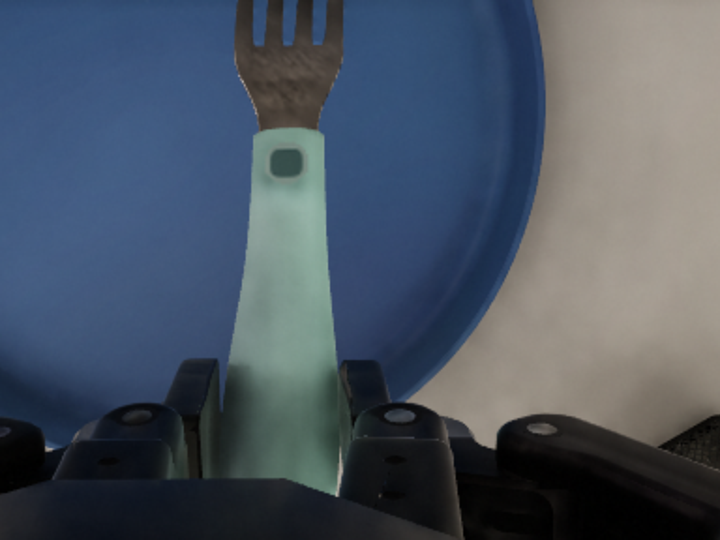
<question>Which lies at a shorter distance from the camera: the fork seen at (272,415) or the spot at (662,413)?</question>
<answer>fork seen at (272,415)</answer>
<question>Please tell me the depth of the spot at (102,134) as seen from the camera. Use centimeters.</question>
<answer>32.6</answer>
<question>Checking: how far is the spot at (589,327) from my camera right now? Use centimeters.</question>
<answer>36.1</answer>
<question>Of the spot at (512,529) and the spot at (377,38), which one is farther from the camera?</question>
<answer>spot at (377,38)</answer>
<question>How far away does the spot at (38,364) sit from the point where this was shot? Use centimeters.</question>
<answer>34.1</answer>
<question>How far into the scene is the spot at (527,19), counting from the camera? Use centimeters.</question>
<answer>31.1</answer>
